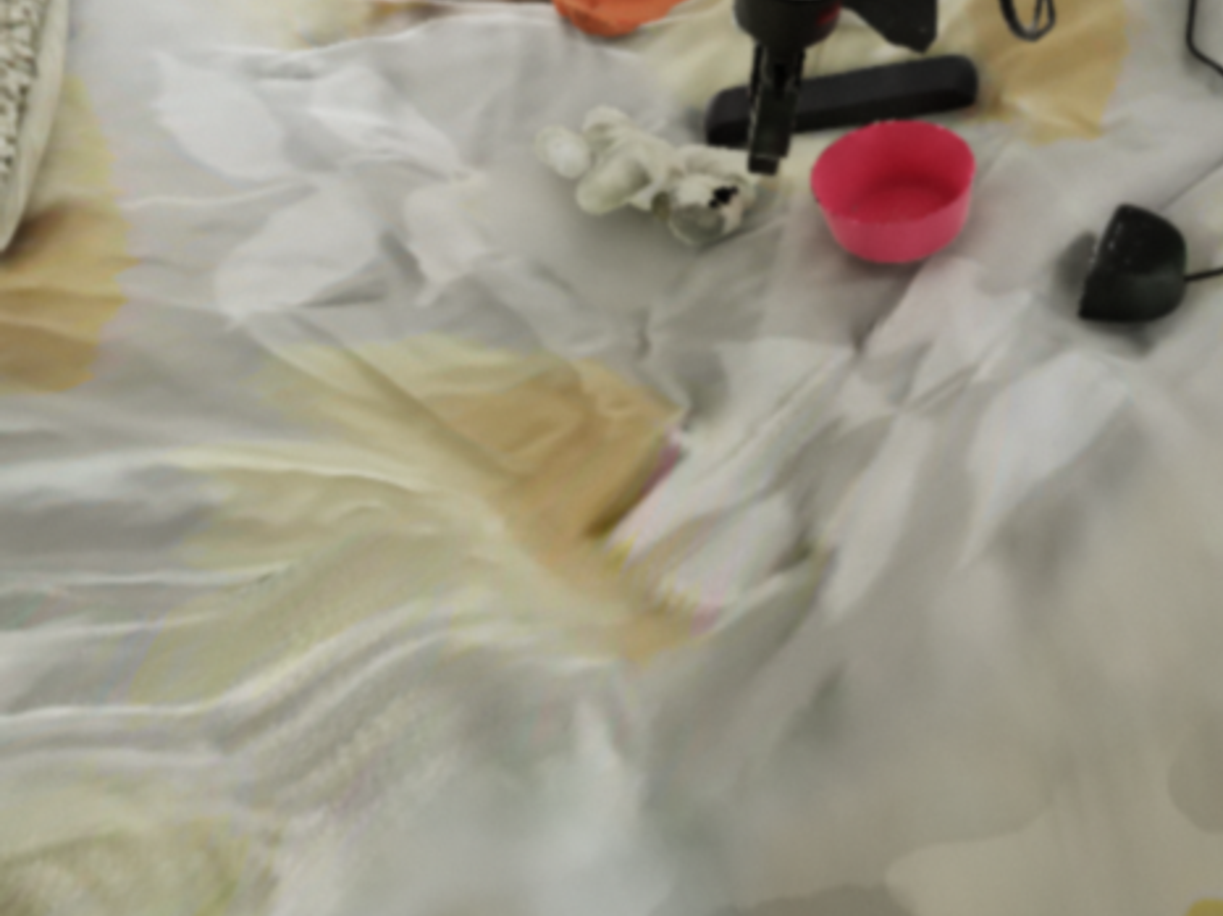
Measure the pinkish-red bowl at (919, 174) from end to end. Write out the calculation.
True size ≈ 11.9 cm
Endpoints: (811, 191), (970, 191)
Apparent size = 970 - 811 = 159 px
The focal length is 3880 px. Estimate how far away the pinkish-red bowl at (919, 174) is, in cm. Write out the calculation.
Depth = focal length * true size / apparent size = 3880 * 11.9 / 159 = 290.4 cm
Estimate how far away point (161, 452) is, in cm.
275.0
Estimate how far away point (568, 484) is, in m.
2.71
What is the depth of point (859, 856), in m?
2.49
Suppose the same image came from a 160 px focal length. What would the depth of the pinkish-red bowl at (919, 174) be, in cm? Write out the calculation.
Depth = focal length * true size / apparent size = 160 * 11.9 / 159 = 12.0 cm
